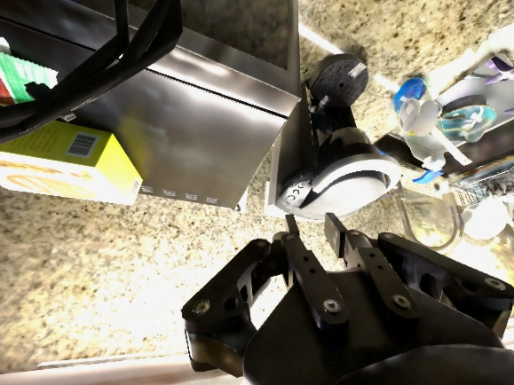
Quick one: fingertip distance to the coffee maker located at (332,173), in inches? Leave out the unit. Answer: 6.0
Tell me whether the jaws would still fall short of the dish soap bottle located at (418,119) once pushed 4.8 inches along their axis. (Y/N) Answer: Y
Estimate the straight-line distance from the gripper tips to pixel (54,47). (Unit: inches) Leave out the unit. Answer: 9.6
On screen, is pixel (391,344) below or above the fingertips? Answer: below
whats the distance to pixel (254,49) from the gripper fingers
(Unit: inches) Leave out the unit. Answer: 6.9
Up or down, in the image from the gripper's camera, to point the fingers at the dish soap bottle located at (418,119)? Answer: up
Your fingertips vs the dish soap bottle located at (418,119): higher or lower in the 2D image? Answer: lower
